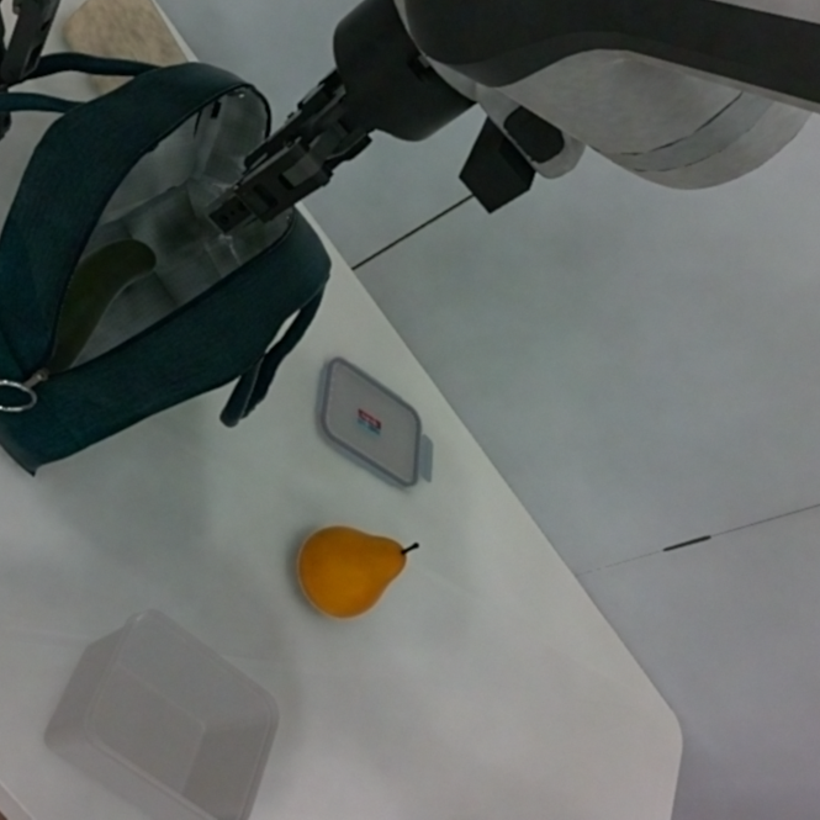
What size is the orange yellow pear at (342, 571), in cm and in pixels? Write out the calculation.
Actual size ≈ 7.1 cm
Edges: (297, 561), (389, 583)
Size in pixels = √((389 − 297)² + (583 − 561)²) = 95 px
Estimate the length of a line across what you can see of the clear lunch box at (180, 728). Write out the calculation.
Actual size ≈ 12.9 cm
Edges: (77, 662), (261, 781)
Size in pixels = √((261 − 77)² + (781 − 662)²) = 219 px
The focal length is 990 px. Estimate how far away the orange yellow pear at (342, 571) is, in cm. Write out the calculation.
Distance from the camera = focal length × actual size / size in pixels = 990 × 7.1 / 95 = 74.0 cm
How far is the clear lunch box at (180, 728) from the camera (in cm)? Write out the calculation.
Distance from the camera = focal length × actual size / size in pixels = 990 × 12.9 / 219 = 58.3 cm
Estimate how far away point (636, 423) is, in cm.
92.6
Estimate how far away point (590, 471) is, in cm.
97.4
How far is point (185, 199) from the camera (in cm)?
73.6
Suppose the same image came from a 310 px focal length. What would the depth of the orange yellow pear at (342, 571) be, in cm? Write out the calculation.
Distance from the camera = focal length × actual size / size in pixels = 310 × 7.1 / 95 = 23.2 cm
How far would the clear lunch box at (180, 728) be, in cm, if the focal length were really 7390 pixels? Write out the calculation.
Distance from the camera = focal length × actual size / size in pixels = 7390 × 12.9 / 219 = 435.3 cm
